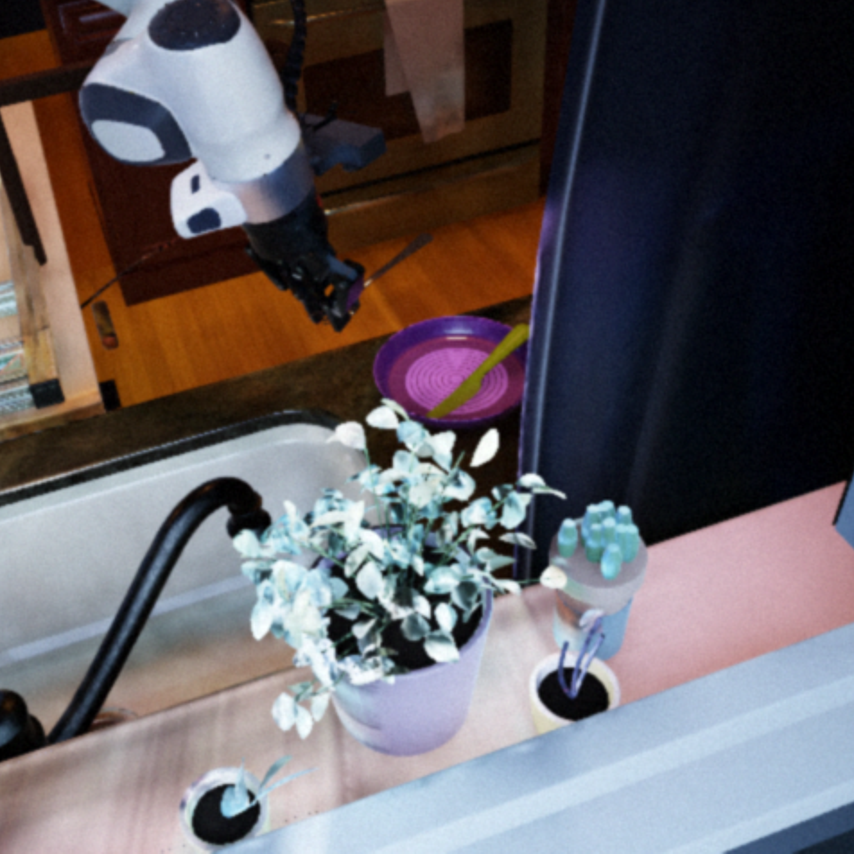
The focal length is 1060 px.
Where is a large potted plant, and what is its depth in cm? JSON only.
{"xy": [386, 661], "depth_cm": 48.5}
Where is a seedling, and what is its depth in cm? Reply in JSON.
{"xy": [553, 679], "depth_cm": 56.2}
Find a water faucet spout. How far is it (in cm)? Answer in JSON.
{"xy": [90, 698], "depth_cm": 72.0}
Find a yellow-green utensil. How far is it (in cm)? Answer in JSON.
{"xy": [460, 397], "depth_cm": 116.1}
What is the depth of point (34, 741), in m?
0.68
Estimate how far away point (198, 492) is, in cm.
73.5
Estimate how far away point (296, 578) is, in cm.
48.9
